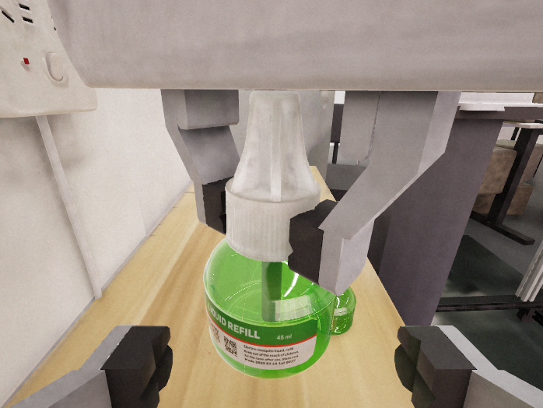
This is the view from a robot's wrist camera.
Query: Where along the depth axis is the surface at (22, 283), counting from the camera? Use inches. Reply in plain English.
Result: The estimated depth of the surface at (22, 283) from the camera is 7.4 in.
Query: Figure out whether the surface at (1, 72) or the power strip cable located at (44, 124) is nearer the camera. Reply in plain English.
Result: Between the surface at (1, 72) and the power strip cable located at (44, 124), the nearer to the camera turns out to be the surface at (1, 72).
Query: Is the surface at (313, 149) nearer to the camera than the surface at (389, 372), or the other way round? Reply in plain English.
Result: Between the surface at (389, 372) and the surface at (313, 149), the lens is nearest to the surface at (389, 372).
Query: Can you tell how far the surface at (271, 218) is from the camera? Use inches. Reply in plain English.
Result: The camera depth at the surface at (271, 218) is 2.6 in.
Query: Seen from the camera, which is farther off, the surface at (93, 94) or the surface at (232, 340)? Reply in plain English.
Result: Depth comparison of the surface at (93, 94) and the surface at (232, 340): the farther is the surface at (93, 94).
